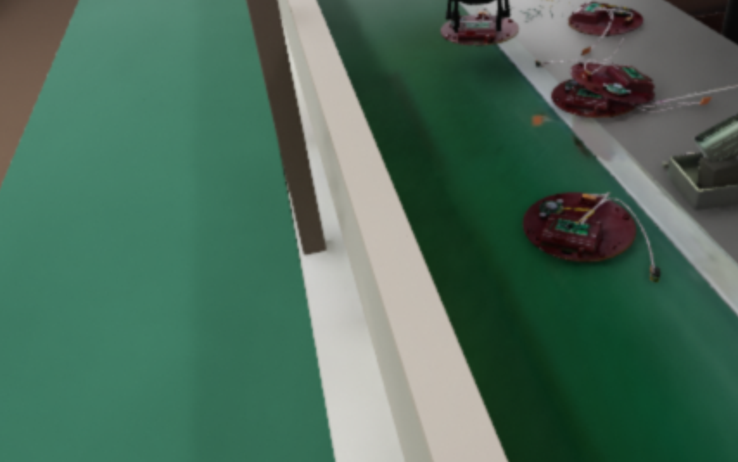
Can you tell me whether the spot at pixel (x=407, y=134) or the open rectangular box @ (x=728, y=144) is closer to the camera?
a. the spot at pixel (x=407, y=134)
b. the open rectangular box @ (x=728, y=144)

b. the open rectangular box @ (x=728, y=144)

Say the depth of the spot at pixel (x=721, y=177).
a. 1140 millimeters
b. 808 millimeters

b. 808 millimeters

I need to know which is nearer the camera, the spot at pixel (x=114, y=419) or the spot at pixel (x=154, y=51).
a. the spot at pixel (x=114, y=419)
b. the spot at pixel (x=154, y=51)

a. the spot at pixel (x=114, y=419)

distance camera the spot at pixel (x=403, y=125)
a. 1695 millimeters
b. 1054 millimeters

b. 1054 millimeters

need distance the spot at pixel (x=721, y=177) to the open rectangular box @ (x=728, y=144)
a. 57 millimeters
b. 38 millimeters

b. 38 millimeters

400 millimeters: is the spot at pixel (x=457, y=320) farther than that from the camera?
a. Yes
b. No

a. Yes

